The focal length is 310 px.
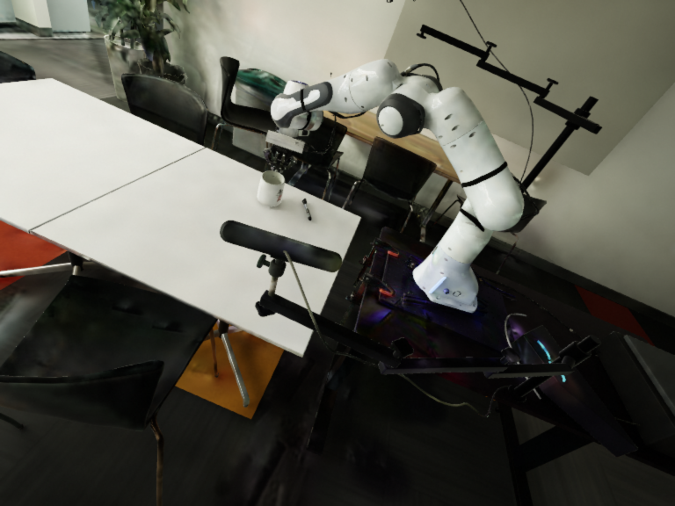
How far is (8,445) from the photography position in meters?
1.02

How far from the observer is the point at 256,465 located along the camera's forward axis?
1.20m

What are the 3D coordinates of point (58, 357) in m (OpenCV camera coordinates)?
(-0.771, 0.290, 0.866)

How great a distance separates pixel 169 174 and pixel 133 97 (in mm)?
834

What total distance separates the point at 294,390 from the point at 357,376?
34.3 centimetres

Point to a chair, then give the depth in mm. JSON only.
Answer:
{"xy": [58, 372], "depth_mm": 847}

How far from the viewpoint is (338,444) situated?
1.35m

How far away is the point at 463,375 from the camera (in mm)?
835

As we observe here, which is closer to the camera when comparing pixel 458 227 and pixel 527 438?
pixel 458 227

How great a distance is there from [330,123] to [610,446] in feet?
6.46

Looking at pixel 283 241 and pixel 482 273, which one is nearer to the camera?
pixel 283 241

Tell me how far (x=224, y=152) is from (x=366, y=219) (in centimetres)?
145.6

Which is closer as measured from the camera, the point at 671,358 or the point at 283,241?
the point at 283,241

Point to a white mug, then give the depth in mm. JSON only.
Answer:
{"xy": [268, 194], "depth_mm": 1170}

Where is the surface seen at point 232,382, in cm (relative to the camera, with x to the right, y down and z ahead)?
(-46.8, 57.8, 139.6)

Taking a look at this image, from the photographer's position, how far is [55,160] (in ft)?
3.33

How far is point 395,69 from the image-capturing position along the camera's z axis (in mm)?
784

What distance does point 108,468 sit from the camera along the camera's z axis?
105.4cm

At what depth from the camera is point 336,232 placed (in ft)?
4.06
